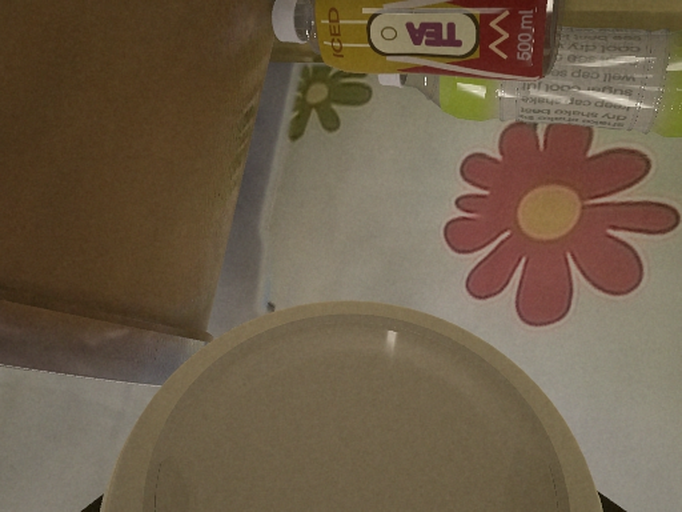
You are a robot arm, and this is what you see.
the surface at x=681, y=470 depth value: 0.372m
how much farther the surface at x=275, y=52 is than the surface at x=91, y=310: 0.241m
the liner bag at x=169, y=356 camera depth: 0.320m
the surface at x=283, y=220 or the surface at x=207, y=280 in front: the surface at x=207, y=280
